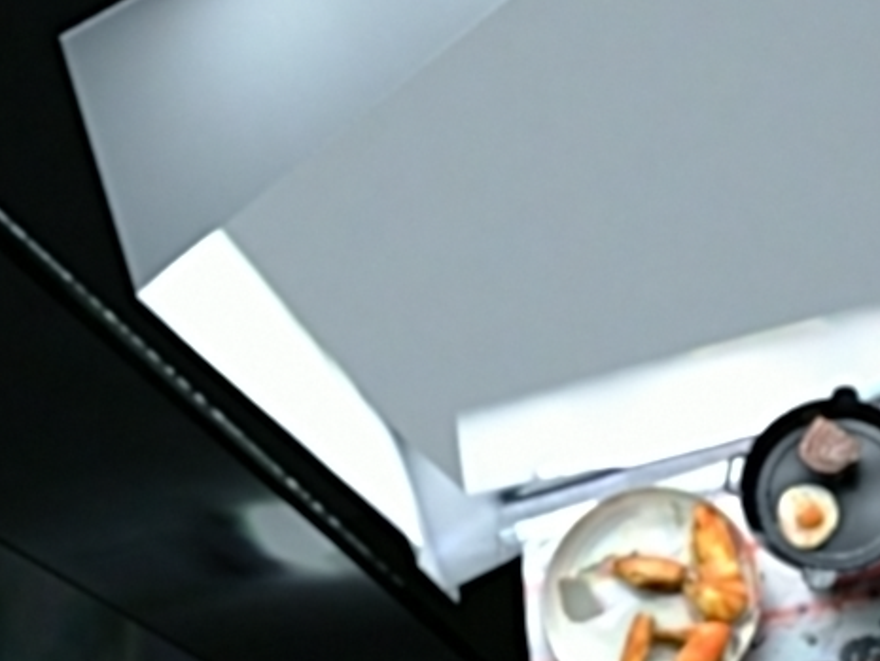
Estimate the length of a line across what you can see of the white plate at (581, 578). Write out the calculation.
Physical size ≈ 19.5 cm
Edge pixels: (539, 596), (760, 596)
Size in the image = 760 - 539 = 221 px
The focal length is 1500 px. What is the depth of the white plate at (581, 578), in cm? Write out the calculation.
Distance = focal length * physical size / size in the image = 1500 * 19.5 / 221 = 132.4 cm
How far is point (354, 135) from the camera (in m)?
1.082
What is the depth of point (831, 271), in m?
1.384
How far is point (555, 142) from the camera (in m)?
1.136
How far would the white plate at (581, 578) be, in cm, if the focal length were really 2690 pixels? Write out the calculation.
Distance = focal length * physical size / size in the image = 2690 * 19.5 / 221 = 237.4 cm
